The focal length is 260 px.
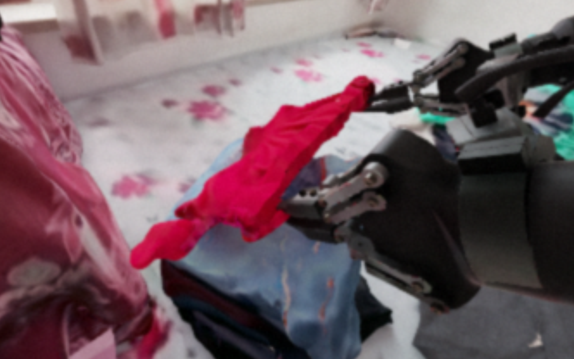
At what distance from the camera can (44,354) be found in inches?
11.34

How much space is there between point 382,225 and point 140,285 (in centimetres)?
37.5

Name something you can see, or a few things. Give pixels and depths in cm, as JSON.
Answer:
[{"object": "red garment", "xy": [229, 199], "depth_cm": 21.7}]

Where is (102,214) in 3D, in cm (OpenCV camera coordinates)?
(-31.4, 5.8, 38.6)

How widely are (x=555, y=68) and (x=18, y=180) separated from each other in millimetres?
557

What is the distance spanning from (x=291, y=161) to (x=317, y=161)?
20.8cm

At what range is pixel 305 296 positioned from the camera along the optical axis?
0.969 ft

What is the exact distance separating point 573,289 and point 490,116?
82 millimetres

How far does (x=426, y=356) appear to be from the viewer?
58.5 cm

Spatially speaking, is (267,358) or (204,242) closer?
(204,242)

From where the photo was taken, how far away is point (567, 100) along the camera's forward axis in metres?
1.035

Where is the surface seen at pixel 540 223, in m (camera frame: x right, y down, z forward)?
(0.073, 0.013, 0.099)

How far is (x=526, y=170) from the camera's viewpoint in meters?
0.104

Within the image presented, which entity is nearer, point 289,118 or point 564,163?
point 564,163

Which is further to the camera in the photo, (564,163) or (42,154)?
(42,154)

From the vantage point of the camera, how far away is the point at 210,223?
0.726 feet

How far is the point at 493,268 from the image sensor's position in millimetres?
109

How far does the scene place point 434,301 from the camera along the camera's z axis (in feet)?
0.492
